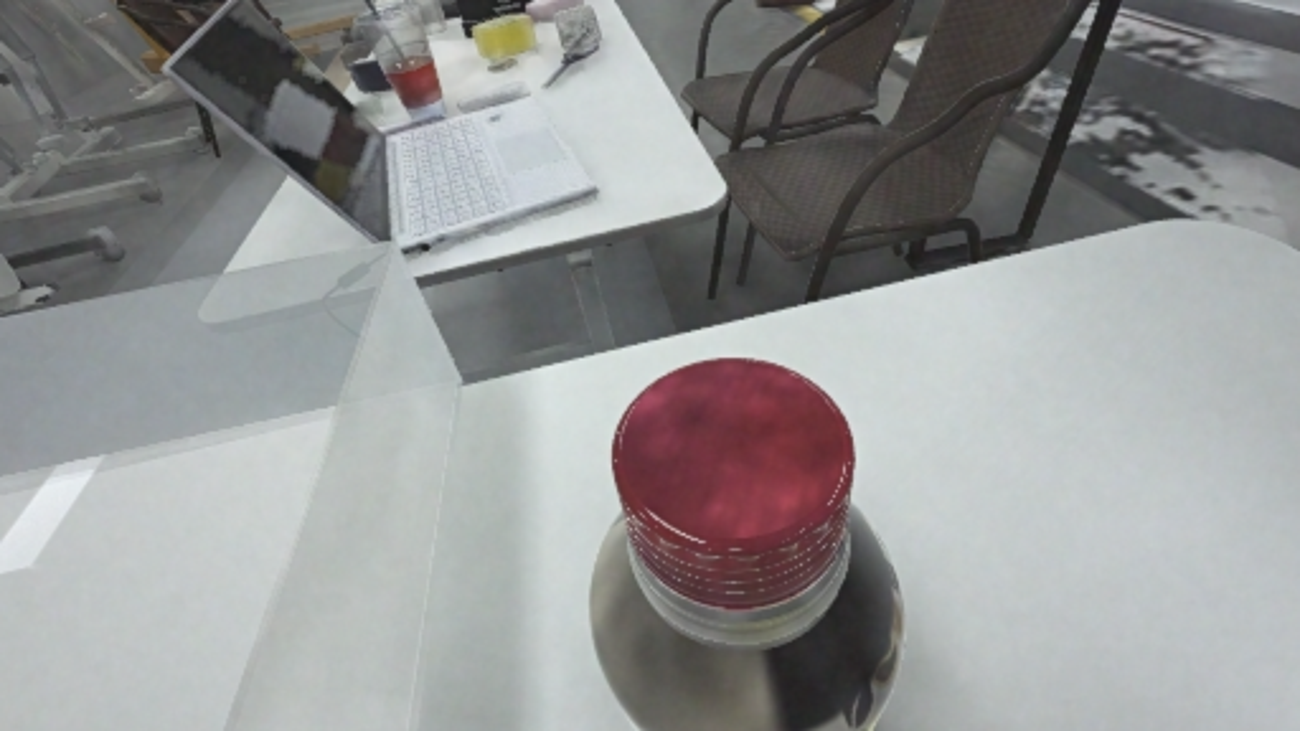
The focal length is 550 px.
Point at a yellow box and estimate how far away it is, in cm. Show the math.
Location: (509, 34)
Opposite edges: (475, 45), (535, 28)
Size in the image = sqrt((535 - 475)^2 + (45 - 28)^2) = 62 px
Physical size ≈ 12.5 cm
Depth = focal length * physical size / size in the image = 550 * 12.5 / 62 = 110.9 cm
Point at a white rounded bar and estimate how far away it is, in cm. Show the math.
Location: (524, 87)
Opposite edges: (459, 106), (530, 87)
Size in the image = sqrt((530 - 459)^2 + (106 - 87)^2) = 73 px
Physical size ≈ 11.8 cm
Depth = focal length * physical size / size in the image = 550 * 11.8 / 73 = 88.9 cm
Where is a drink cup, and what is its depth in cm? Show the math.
Location: (384, 34)
Opposite edges: (378, 64), (431, 50)
Size in the image = sqrt((431 - 378)^2 + (64 - 50)^2) = 55 px
Physical size ≈ 8.2 cm
Depth = focal length * physical size / size in the image = 550 * 8.2 / 55 = 82.0 cm
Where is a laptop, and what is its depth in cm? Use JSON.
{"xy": [361, 178], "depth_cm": 65.9}
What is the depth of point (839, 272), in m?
1.56
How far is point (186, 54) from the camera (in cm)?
48.5
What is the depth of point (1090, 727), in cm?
15.8
